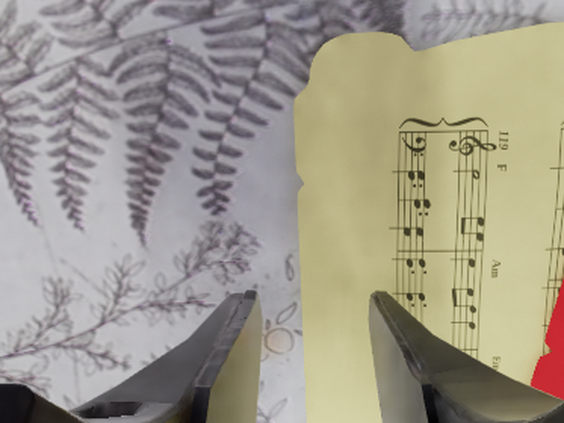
Q: Which sits in front relative to the camera, the point at [209, 399] or the point at [384, 405]?
A: The point at [209, 399]
Q: Measure how far the point at [343, 413] and the point at [73, 325] are from each other. In centimeters, please. Roughly is fine.
A: Around 8cm
Q: Checking: how far is the point at [520, 239] from my camera right now (centimeters)? Roughly is fine.
A: Around 16cm
